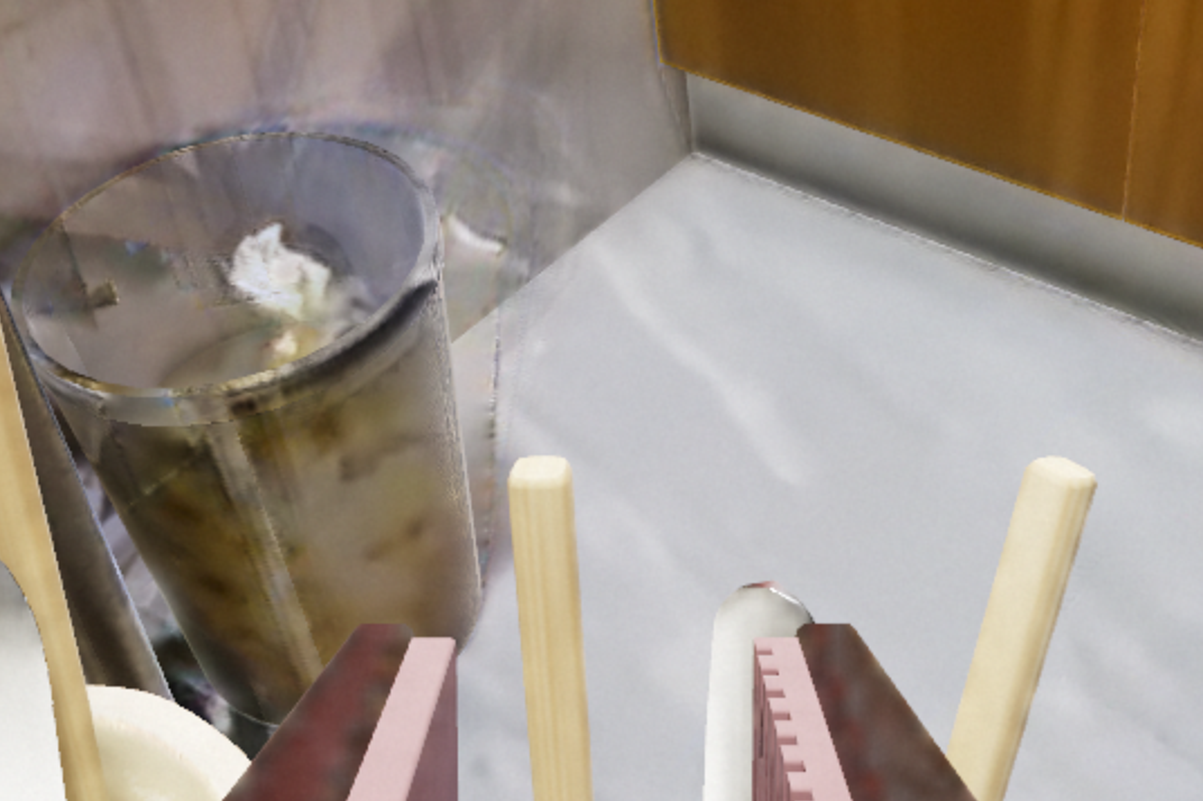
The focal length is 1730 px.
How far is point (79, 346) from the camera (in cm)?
103.1
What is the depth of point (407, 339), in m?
0.946
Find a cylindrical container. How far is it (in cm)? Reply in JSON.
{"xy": [324, 422], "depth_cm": 92.3}
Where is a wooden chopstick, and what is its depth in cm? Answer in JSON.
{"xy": [551, 663], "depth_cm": 18.0}
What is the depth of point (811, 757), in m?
0.097
